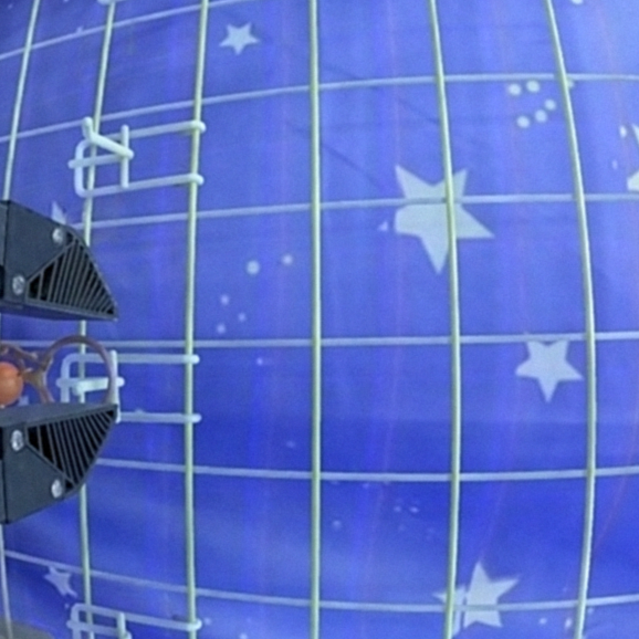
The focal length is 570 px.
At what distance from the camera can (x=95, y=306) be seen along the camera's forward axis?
0.169 meters

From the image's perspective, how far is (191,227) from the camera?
217 millimetres

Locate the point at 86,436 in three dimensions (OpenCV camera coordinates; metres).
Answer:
(-0.069, 0.035, 0.160)

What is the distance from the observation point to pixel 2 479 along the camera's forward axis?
4.53 inches

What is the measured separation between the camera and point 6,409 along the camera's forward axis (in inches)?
5.88

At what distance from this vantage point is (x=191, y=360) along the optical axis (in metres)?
0.211

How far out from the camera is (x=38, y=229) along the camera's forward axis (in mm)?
134

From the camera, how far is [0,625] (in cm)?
23.3

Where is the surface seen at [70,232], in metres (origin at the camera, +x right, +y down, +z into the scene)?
(-0.071, -0.024, 0.152)

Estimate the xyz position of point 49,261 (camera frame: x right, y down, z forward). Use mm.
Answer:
(-71, -15, 140)

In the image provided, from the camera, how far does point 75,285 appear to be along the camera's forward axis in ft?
0.510

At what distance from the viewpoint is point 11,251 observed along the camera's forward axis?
0.121 m
